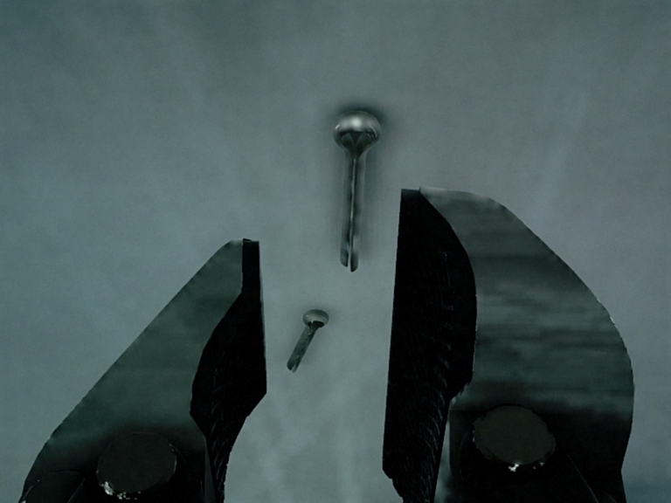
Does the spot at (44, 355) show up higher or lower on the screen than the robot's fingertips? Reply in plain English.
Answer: In the picture, the spot at (44, 355) appears lower than the robot's fingertips.
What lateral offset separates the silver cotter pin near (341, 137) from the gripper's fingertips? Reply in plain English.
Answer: Something like 0.2 centimeters to the right.
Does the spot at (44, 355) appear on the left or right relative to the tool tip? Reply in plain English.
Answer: Left, no doubt.
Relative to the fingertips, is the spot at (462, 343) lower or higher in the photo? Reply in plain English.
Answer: In the photo, the spot at (462, 343) appears lower than the fingertips.
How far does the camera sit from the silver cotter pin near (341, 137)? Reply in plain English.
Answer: Its depth is about 13.7 centimeters.
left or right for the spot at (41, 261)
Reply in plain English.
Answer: My answer: left.
